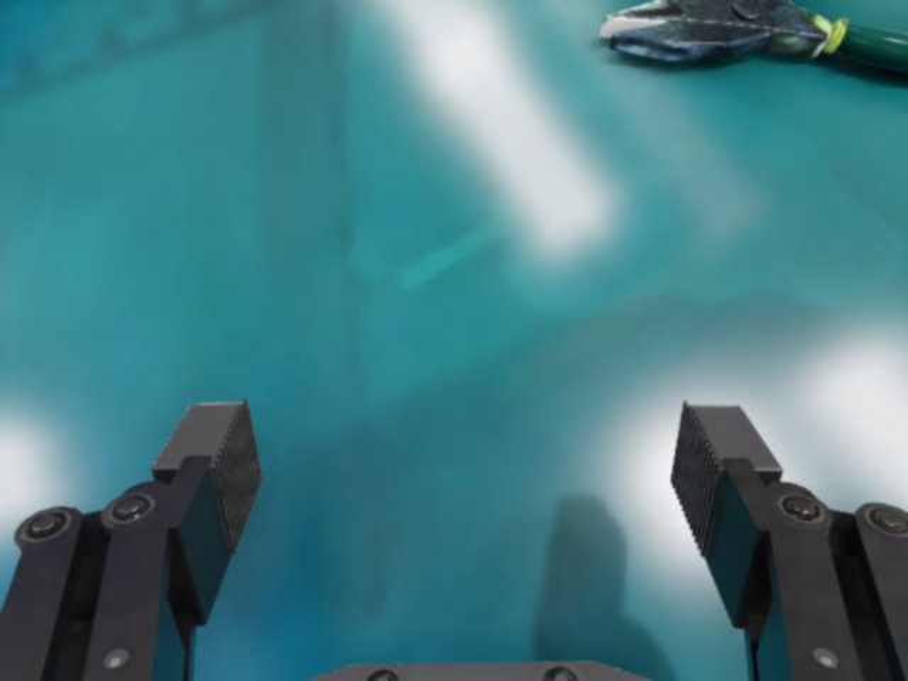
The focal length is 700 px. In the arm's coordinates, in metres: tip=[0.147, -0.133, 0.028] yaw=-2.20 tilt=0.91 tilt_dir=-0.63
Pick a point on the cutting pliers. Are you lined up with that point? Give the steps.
Cutting pliers: pixel (681, 41)
Where the gripper would land if it went straight down: (464, 470)
Offset right in the image ≈ 0.058 m
Offset up in the image ≈ 0.112 m
Image right, in the arm's axes = (cos(yaw), sin(yaw)) = (cos(-2.20), sin(-2.20)) = (-0.589, -0.808)
Image up, in the arm's axes = (-sin(yaw), cos(yaw)) = (0.808, -0.589)
Move = offset right · image right + offset up · image up = 0.058 · (-0.589, -0.808) + 0.112 · (0.808, -0.589) = (0.056, -0.113) m
New position = tip + move = (0.147, -0.133) + (0.056, -0.113) = (0.203, -0.246) m
Distance to move = √(0.056² + (-0.113)²) = 0.126 m
Lined up (within 0.02 m)? 0.126 ≥ 0.02, so no
